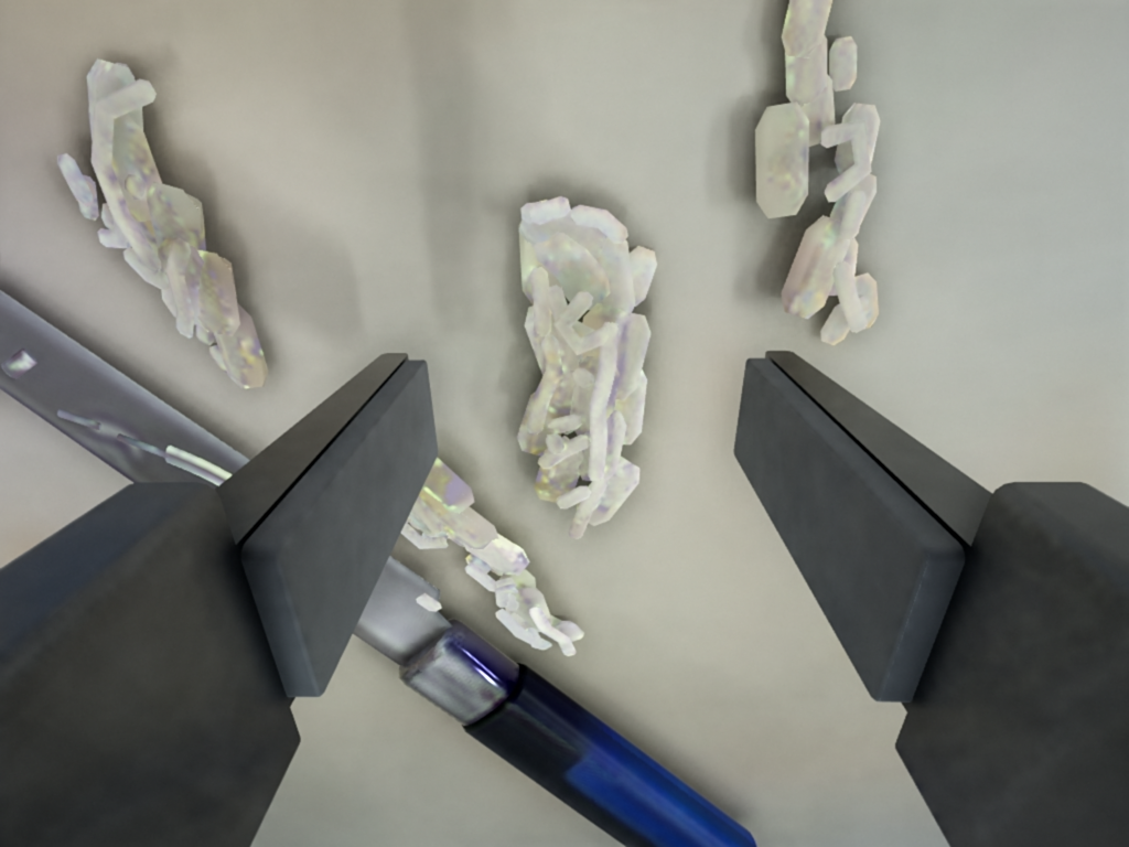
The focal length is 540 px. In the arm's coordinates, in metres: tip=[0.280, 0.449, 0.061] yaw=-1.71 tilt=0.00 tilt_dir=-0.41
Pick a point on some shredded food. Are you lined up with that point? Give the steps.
Shredded food: pixel (442, 502)
Spot straight below the gripper: (583, 375)
Offset right in the picture ≈ -0.031 m
Offset up in the picture ≈ -0.031 m
Picture right, in the arm's axes = (cos(yaw), sin(yaw)) = (cos(-1.71), sin(-1.71)) = (-0.139, -0.990)
Picture up, in the arm's axes = (-sin(yaw), cos(yaw)) = (0.990, -0.139)
Move = offset right · picture right + offset up · picture up = -0.031 · (-0.139, -0.990) + (-0.031) · (0.990, -0.139) = (-0.026, 0.035) m
New position = tip + move = (0.280, 0.449) + (-0.026, 0.035) = (0.254, 0.484) m
Distance to move = √((-0.026)² + 0.035²) = 0.044 m
Lined up (within 0.02 m)? 0.044 ≥ 0.02, so no
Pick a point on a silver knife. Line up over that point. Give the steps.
Silver knife: pixel (582, 759)
Spot straight below the gripper: (583, 375)
Offset right in the picture ≈ 0.001 m
Offset up in the picture ≈ -0.108 m
Picture right, in the arm's axes = (cos(yaw), sin(yaw)) = (cos(-1.71), sin(-1.71)) = (-0.139, -0.990)
Picture up, in the arm's axes = (-sin(yaw), cos(yaw)) = (0.990, -0.139)
Move = offset right · picture right + offset up · picture up = 0.001 · (-0.139, -0.990) + (-0.108) · (0.990, -0.139) = (-0.107, 0.014) m
New position = tip + move = (0.280, 0.449) + (-0.107, 0.014) = (0.173, 0.463) m
Distance to move = √((-0.107)² + 0.014²) = 0.108 m
Already lined up (within 0.02 m)? 0.108 ≥ 0.02, so no
